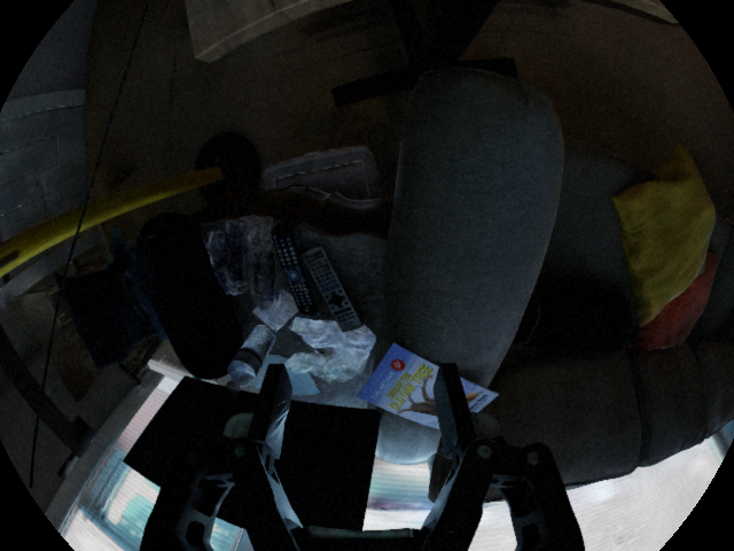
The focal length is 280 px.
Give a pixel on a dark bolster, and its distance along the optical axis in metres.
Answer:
(184, 311), 0.469 metres

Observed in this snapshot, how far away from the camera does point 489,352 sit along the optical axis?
17.04 inches

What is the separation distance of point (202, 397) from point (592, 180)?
1.140 meters

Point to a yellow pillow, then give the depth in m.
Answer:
(673,222), 0.373 m

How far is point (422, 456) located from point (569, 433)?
383 mm

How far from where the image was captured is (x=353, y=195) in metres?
0.890

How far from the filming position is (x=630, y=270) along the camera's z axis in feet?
1.729

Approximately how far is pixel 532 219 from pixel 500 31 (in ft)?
3.023

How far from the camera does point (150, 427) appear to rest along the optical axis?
1.545 ft

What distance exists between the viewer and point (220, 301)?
53.6 cm

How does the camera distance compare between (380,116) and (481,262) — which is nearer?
(481,262)

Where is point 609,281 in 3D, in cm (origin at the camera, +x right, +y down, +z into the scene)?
(68.9, 1.8, 57.3)

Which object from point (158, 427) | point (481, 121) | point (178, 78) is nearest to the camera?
point (481, 121)

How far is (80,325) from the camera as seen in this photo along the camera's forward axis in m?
0.588

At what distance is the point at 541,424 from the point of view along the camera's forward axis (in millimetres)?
479

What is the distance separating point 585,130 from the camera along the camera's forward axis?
0.758m

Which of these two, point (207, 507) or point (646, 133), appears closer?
point (207, 507)

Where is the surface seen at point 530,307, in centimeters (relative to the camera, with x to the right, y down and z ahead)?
(36.2, 7.0, 53.7)

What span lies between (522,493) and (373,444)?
50.6 centimetres
